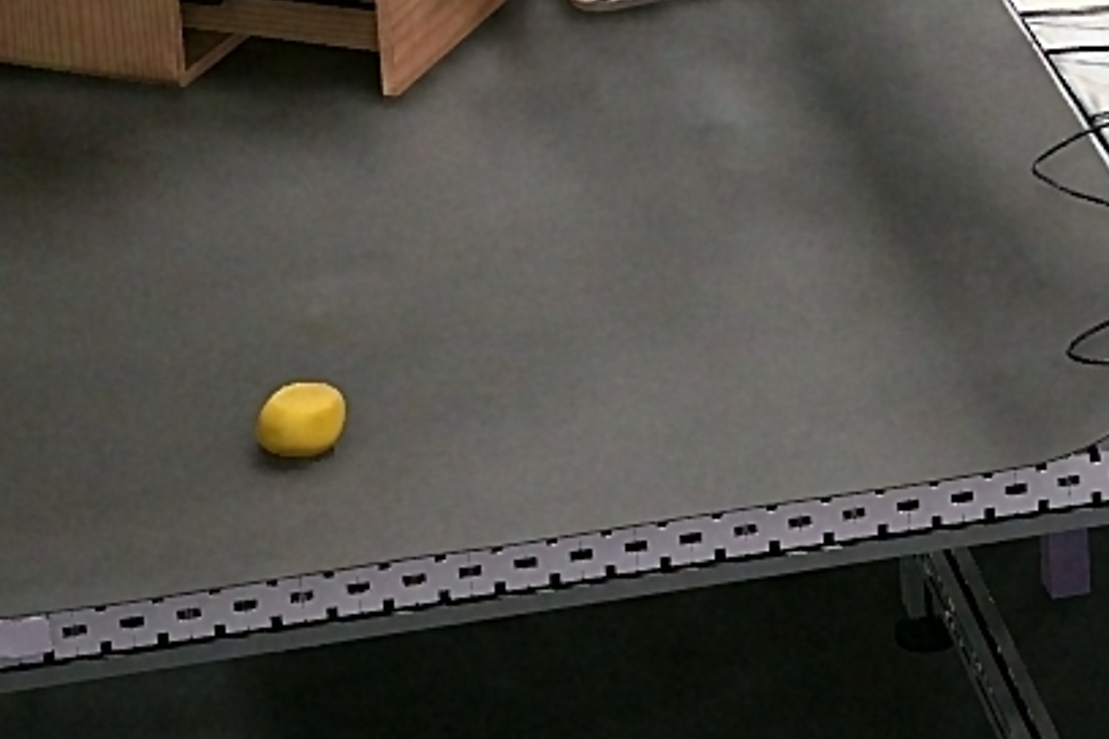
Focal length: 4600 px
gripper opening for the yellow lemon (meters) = 0.07
